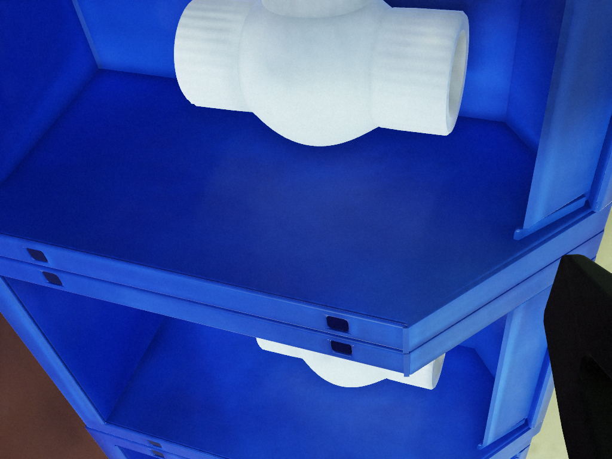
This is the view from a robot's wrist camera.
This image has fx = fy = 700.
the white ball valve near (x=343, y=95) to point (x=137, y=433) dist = 184 millimeters
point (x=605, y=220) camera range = 184 millimeters
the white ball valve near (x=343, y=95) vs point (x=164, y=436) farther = point (x=164, y=436)
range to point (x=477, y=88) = 196 millimeters
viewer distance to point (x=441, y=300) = 165 millimeters
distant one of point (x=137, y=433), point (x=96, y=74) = point (x=137, y=433)
